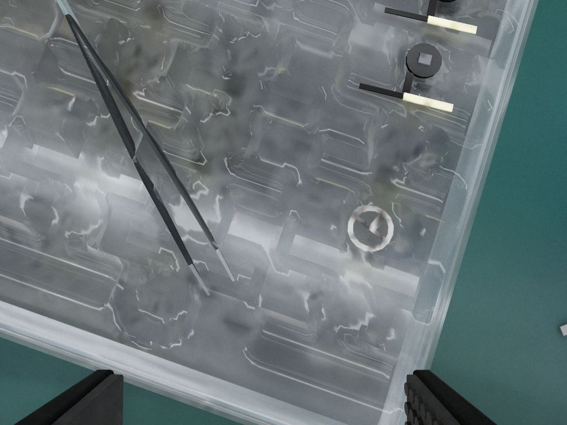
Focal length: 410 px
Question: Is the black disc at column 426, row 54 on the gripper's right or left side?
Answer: Right.

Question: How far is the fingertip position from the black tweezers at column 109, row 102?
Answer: Approximately 0.112 meters.

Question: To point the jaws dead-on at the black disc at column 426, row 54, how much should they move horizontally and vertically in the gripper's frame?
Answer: 0.060 meters right and 0.114 meters up.

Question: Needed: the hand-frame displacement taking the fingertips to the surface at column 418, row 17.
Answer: 0.058 meters right, 0.130 meters up and 0.040 meters forward.

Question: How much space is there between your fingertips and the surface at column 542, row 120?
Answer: Approximately 0.148 meters.

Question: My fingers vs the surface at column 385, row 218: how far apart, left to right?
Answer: 0.043 meters right.

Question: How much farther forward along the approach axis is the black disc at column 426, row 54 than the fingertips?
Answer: Approximately 0.038 meters.

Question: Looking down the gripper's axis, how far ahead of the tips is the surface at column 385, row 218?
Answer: Approximately 0.035 meters.

